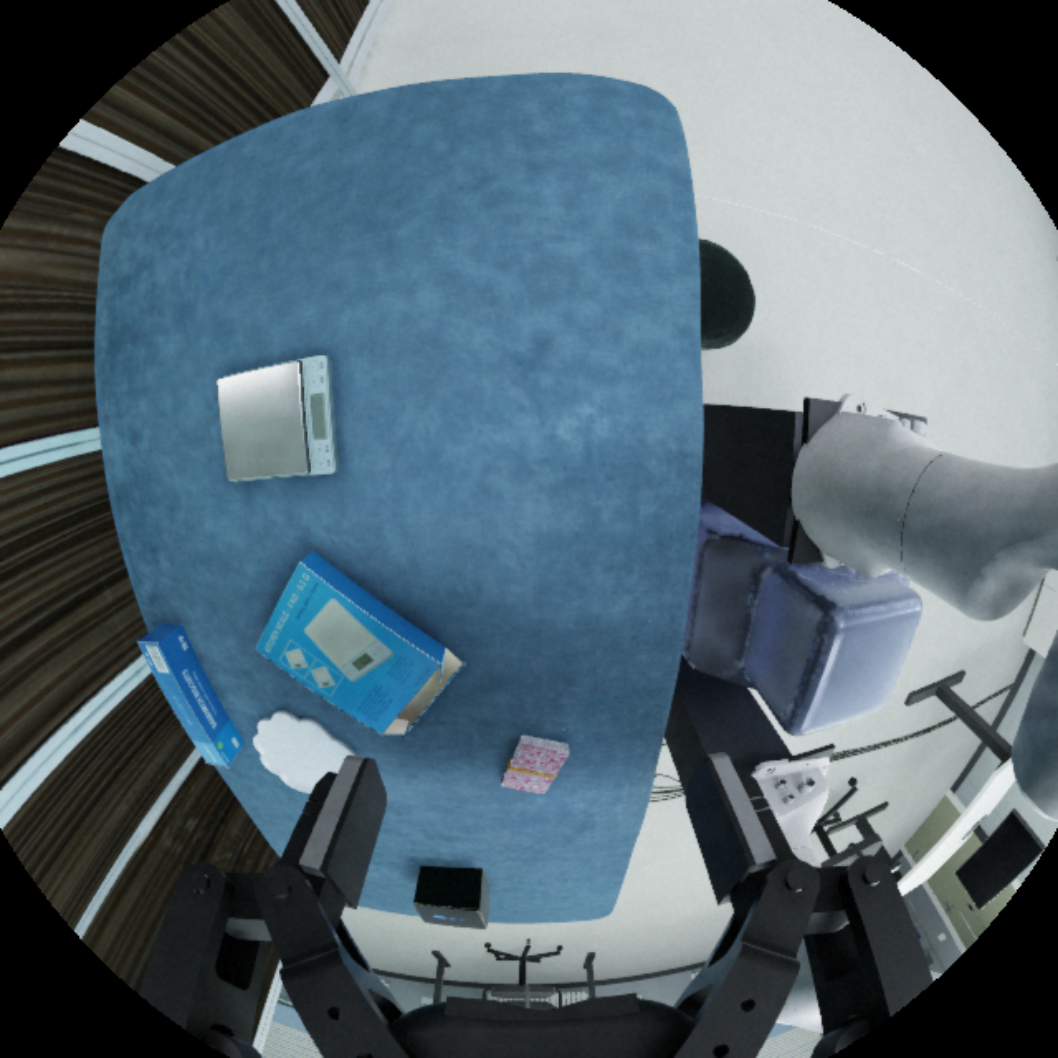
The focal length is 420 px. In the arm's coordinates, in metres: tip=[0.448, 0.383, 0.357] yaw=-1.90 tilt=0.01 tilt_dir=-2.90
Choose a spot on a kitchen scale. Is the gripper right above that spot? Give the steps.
Kitchen scale: at (270, 405)
Going straight down, the gripper lands at: (530, 509)
Offset right in the image ≈ -0.233 m
Offset up in the image ≈ 0.103 m
Image right, in the arm's axes = (cos(yaw), sin(yaw)) = (cos(-1.90), sin(-1.90)) = (-0.323, -0.946)
Image up, in the arm's axes = (-sin(yaw), cos(yaw)) = (0.946, -0.323)
Move = offset right × image right + offset up × image up = -0.233 × (-0.323, -0.946) + 0.103 × (0.946, -0.323) = (0.173, 0.187) m
New position = tip + move = (0.448, 0.383) + (0.173, 0.187) = (0.621, 0.570) m
Distance to move = √(0.173² + 0.187²) = 0.255 m
Lined up (within 0.02 m)? 0.255 ≥ 0.02, so no
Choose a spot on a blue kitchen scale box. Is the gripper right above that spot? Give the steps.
Blue kitchen scale box: at (371, 638)
Going straight down, the gripper lands at: (530, 509)
Offset right in the image ≈ -0.152 m
Offset up in the image ≈ -0.118 m
Image right, in the arm's axes = (cos(yaw), sin(yaw)) = (cos(-1.90), sin(-1.90)) = (-0.323, -0.946)
Image up, in the arm's axes = (-sin(yaw), cos(yaw)) = (0.946, -0.323)
Move = offset right × image right + offset up × image up = -0.152 × (-0.323, -0.946) + (-0.118) × (0.946, -0.323) = (-0.063, 0.182) m
New position = tip + move = (0.448, 0.383) + (-0.063, 0.182) = (0.385, 0.565) m
Distance to move = √((-0.063)² + 0.182²) = 0.193 m
Lined up (within 0.02 m)? 0.193 ≥ 0.02, so no
